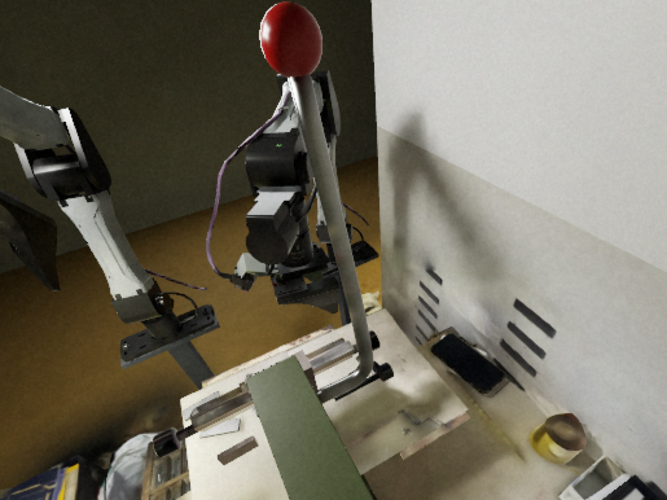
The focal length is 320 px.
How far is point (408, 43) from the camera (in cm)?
65.6
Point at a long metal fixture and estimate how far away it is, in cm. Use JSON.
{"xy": [229, 400], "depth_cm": 47.4}
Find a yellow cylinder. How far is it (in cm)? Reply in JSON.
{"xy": [558, 448], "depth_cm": 58.3}
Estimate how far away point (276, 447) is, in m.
0.286
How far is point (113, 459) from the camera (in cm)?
100.2
